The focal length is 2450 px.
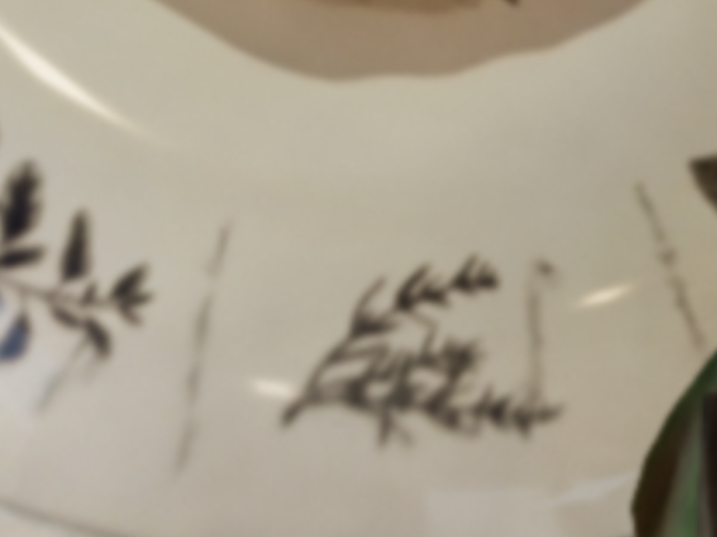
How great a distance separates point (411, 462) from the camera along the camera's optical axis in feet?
1.707

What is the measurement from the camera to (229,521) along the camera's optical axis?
0.512 metres

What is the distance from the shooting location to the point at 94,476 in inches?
19.99

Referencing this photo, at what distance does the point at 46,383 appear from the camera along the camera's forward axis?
0.509 meters

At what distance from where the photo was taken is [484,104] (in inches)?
20.05

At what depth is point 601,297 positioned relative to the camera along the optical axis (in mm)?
521

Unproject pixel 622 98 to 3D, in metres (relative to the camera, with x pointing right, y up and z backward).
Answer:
(0.055, 0.036, -0.508)

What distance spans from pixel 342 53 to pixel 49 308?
0.080 metres

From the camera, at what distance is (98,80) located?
1.652 feet

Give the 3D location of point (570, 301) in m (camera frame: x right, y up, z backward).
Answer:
(0.045, -0.007, -0.522)

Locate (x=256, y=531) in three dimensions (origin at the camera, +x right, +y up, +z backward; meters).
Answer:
(-0.021, -0.055, -0.513)

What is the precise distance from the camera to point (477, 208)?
1.708ft

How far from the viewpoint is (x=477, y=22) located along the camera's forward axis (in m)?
0.498
